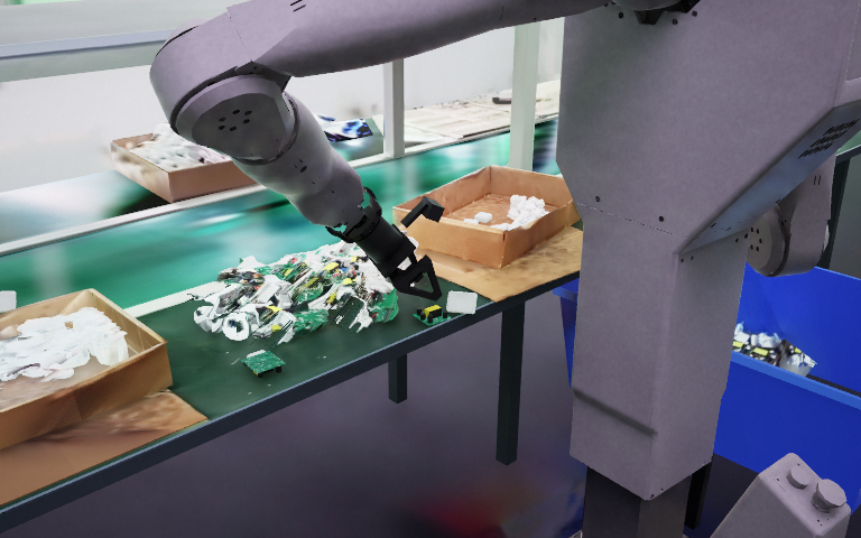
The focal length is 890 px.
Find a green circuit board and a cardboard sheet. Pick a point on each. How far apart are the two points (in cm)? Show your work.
Green circuit board: pixel (431, 314), depth: about 140.6 cm
Cardboard sheet: pixel (16, 481), depth: about 101.8 cm
Gap in the image plane: about 50.4 cm
Depth gap = 140.6 - 101.8 = 38.8 cm
Distance = sqrt(gap in the image plane^2 + depth gap^2) = sqrt(50.4^2 + 38.8^2) = 63.6 cm
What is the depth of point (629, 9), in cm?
109.4
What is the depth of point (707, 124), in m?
1.050
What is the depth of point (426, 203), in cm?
135.4
